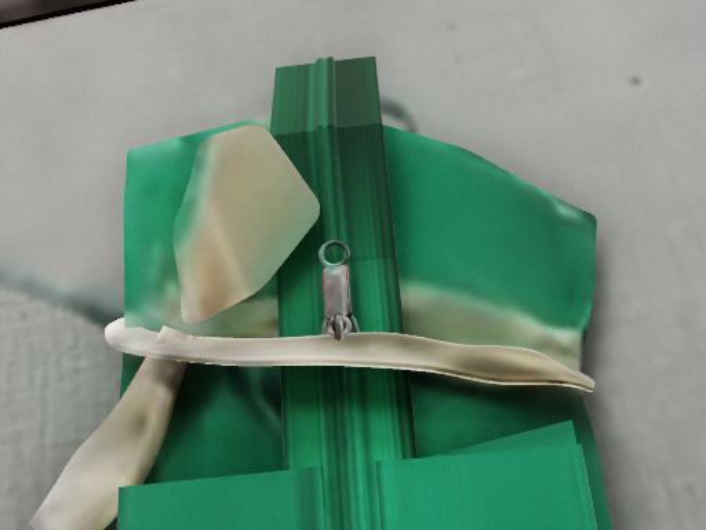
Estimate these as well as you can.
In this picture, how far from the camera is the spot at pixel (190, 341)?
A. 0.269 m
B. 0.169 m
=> B
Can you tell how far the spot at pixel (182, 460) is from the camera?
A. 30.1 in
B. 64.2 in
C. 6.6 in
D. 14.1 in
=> C
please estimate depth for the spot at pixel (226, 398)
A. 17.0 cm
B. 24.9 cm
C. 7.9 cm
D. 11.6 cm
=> A
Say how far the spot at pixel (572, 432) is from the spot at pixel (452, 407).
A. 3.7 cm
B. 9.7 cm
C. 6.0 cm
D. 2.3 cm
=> D
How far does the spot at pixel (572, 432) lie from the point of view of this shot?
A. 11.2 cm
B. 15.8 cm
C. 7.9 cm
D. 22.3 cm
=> B
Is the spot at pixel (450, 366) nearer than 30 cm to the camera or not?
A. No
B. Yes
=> B
